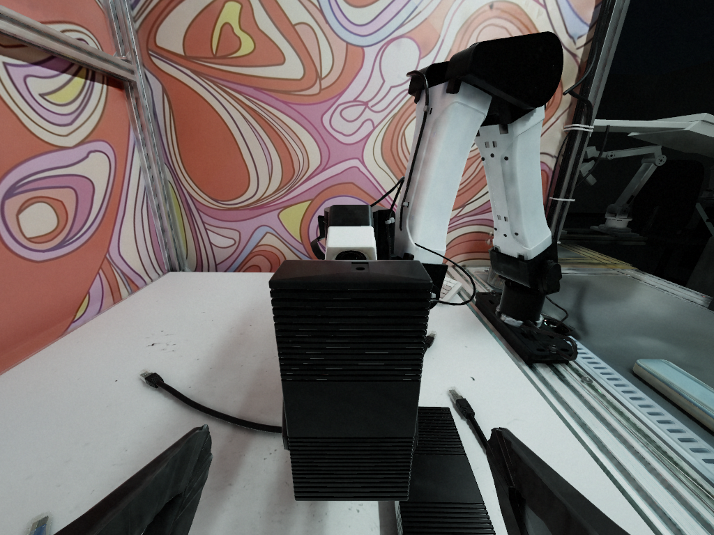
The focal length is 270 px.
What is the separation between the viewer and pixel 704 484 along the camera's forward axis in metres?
0.255

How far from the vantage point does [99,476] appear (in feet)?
0.803

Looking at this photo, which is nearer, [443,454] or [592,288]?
[443,454]

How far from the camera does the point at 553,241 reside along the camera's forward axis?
39.8 cm

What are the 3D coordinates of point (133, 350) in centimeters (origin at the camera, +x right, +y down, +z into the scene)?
(-33.2, 12.4, 40.5)

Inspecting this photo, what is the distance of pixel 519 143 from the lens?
31.1 centimetres

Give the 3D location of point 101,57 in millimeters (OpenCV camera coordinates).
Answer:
(-474, -390, 506)

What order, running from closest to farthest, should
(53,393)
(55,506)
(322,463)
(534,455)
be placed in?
(534,455)
(322,463)
(55,506)
(53,393)

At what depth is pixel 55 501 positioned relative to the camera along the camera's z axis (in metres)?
0.226

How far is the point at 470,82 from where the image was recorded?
0.825 feet

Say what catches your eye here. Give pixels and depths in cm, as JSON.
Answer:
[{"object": "black network lead plug", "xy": [454, 393], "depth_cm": 33.5}, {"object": "black ethernet cable", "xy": [248, 424], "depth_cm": 29.0}, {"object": "pale case", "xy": [690, 400], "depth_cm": 32.5}, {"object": "black ribbed box", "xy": [341, 309], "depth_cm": 11.4}]

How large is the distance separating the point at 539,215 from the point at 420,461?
0.338 metres

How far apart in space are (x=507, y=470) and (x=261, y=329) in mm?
440

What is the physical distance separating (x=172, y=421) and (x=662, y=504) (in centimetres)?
47.4

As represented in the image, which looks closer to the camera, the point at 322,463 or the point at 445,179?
the point at 322,463

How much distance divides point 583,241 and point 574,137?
586 mm

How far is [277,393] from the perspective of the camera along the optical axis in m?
0.337

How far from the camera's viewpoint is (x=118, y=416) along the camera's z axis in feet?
0.989
